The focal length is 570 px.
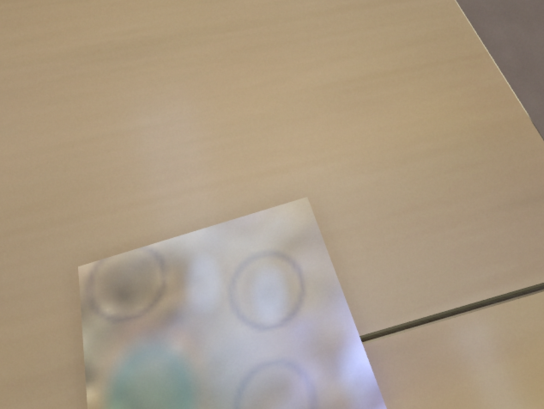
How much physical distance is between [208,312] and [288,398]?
30mm

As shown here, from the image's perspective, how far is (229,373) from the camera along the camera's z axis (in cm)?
14.5

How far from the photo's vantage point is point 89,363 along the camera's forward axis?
0.145 metres

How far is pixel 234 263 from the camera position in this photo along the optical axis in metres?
0.161

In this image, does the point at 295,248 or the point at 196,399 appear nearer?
the point at 196,399

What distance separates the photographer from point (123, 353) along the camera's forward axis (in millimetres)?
147

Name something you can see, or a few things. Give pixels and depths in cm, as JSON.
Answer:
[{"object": "translucent square sticker", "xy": [179, 357], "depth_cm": 14.7}]

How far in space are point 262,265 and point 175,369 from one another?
0.118 ft

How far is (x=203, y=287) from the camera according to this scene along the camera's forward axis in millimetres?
157

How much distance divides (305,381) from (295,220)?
0.047 meters

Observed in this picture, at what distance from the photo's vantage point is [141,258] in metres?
0.161

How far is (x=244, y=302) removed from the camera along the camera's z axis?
0.155m

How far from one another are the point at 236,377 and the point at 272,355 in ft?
0.035

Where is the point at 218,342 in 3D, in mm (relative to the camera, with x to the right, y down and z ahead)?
(-14, 36, 149)

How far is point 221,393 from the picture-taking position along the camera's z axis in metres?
0.142

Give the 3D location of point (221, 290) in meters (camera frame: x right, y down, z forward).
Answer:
(-0.014, 0.023, 0.157)
